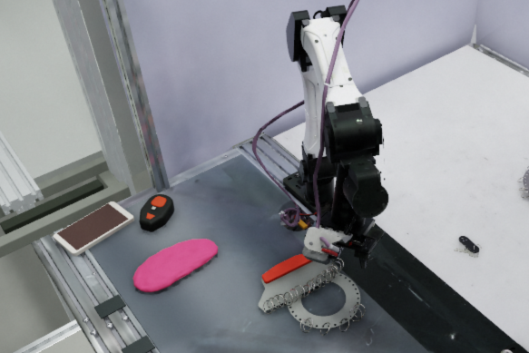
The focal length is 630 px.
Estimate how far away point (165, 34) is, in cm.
127.4
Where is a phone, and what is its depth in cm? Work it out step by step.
Location: (81, 242)
Endpoints: (62, 246), (125, 209)
Apparent size = √((125 − 62)² + (246 − 209)²) = 73 px
True size ≈ 15.0 cm
Depth = focal length × true size ÷ apparent size = 630 × 15.0 ÷ 73 = 129.5 cm
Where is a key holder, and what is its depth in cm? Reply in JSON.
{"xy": [279, 290], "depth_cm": 121.3}
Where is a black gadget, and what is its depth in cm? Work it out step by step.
Location: (152, 212)
Endpoints: (143, 229), (168, 196)
Apparent size = √((168 − 143)² + (229 − 196)²) = 41 px
True size ≈ 9.3 cm
Depth = focal length × true size ÷ apparent size = 630 × 9.3 ÷ 41 = 142.9 cm
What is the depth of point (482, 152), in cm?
150.9
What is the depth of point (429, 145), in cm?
153.5
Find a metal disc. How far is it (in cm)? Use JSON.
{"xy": [297, 309], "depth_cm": 118.3}
